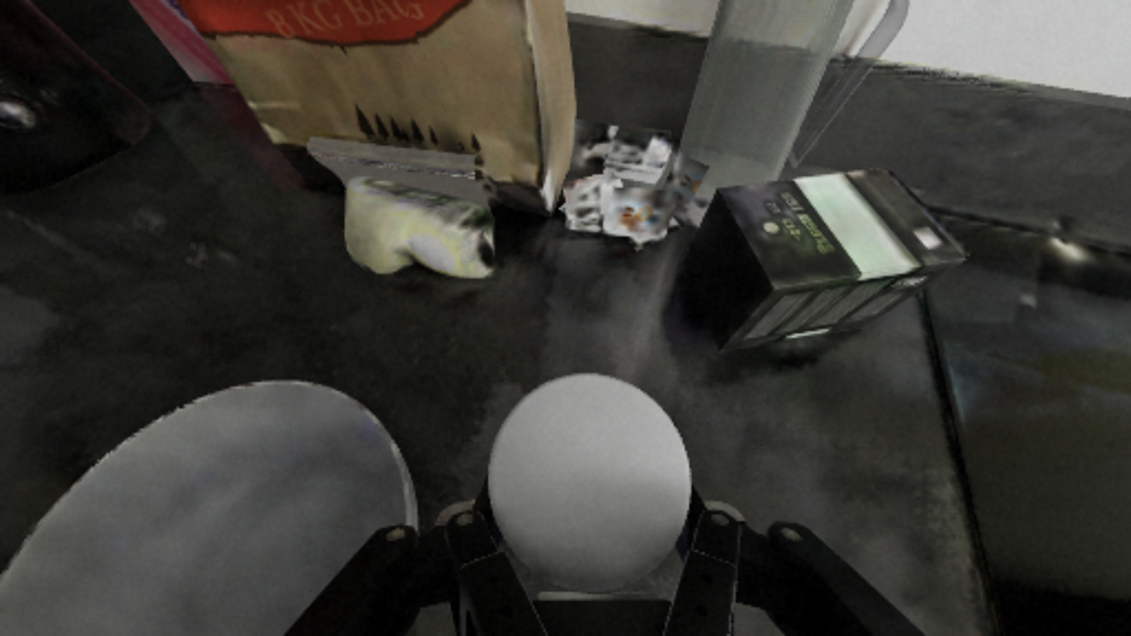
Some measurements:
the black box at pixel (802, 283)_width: 5 inches
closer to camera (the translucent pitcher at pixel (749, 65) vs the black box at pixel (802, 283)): The black box
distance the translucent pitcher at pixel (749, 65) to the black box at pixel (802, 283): 7 inches
